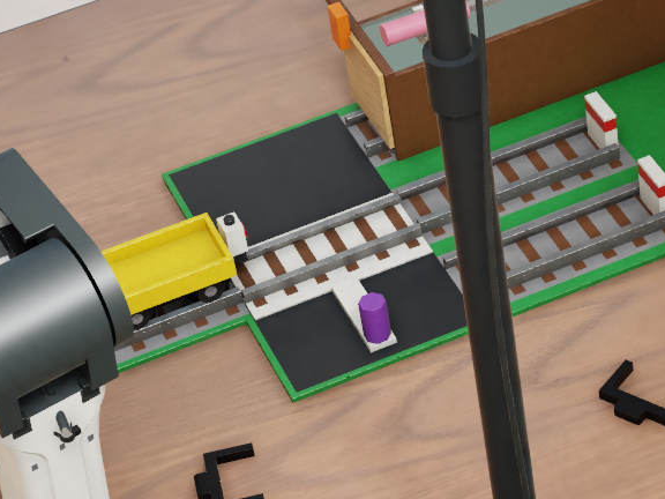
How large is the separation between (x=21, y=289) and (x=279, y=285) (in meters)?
0.615

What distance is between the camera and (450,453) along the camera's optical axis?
5.596 ft

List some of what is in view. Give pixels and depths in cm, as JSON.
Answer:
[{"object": "small white block", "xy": [236, 233], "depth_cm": 181.1}, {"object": "pink rod", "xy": [413, 24], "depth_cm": 187.2}, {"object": "black bracket", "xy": [609, 392], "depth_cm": 171.5}]

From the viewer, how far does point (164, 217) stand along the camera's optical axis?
1925 millimetres

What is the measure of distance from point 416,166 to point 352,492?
32.2 cm

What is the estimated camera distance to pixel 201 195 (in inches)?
75.95

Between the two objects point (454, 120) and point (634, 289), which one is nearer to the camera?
point (454, 120)

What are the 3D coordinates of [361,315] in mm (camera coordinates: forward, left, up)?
(1767, -20, -46)

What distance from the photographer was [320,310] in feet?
5.965

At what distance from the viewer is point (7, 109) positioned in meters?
2.050

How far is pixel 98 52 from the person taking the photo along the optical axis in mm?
2089

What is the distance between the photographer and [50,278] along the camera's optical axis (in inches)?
48.49

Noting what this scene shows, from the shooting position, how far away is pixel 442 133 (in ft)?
4.270

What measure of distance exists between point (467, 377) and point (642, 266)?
159mm

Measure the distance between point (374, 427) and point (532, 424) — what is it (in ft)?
0.352

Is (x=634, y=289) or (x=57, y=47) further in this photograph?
(x=57, y=47)

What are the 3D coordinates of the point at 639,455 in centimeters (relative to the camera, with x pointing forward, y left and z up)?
(168.1, -20.1, -13.5)

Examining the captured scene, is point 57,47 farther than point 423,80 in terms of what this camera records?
Yes
